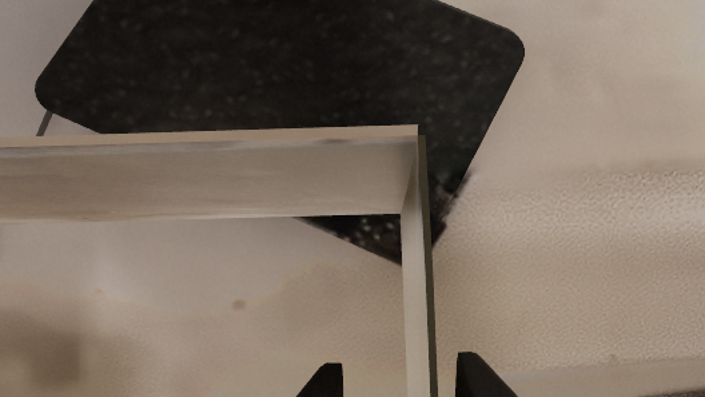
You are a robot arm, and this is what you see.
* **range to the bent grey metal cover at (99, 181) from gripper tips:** 6.7 centimetres
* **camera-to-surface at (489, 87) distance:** 47.7 centimetres
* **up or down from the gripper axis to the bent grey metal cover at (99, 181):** up
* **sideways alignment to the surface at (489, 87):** right 5.9 centimetres
